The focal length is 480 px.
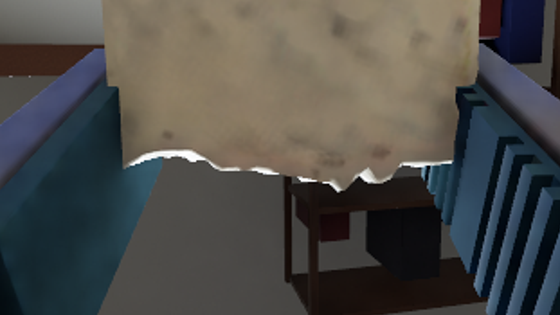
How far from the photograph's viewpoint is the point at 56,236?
0.048m

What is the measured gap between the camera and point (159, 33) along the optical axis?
2.52 inches

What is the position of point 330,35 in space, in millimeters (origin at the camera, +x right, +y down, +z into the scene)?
(7, -17, 64)

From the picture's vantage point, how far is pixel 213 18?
6.4 centimetres

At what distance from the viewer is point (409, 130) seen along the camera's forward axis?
66 millimetres

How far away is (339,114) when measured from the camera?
0.216 feet

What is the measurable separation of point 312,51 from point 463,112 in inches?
0.85

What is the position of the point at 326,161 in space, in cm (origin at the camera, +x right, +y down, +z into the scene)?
(0.7, 0.0, 6.7)

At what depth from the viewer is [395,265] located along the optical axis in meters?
1.951

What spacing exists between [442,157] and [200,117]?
3.4 centimetres

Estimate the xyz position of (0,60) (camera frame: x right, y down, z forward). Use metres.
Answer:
(-0.520, -0.184, 0.888)

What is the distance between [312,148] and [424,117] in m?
0.016

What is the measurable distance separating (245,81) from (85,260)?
3.0cm

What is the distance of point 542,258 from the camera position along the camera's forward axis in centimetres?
4.5

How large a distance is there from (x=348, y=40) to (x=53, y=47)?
0.967m

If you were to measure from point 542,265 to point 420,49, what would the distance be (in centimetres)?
3.2

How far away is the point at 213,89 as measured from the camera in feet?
0.214

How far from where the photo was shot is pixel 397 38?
0.064m
